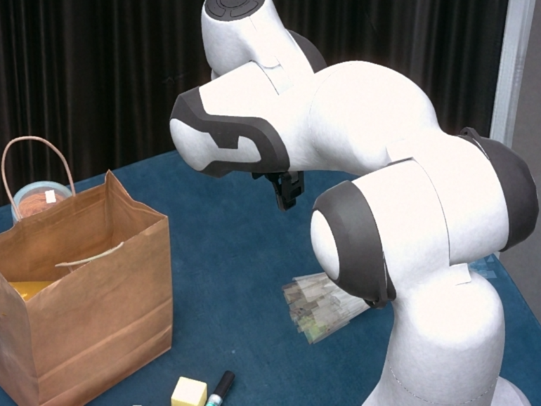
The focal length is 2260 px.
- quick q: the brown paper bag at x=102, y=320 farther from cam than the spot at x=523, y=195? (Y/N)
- Y
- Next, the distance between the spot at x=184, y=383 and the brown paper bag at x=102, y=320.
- 0.5 feet
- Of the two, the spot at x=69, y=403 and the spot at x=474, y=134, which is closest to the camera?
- the spot at x=474, y=134
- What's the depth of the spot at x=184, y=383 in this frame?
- 9.1 feet
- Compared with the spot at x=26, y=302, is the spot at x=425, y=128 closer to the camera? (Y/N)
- Y
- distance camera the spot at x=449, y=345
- 6.8 feet
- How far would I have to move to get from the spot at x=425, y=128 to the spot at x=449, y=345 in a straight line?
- 0.7 feet
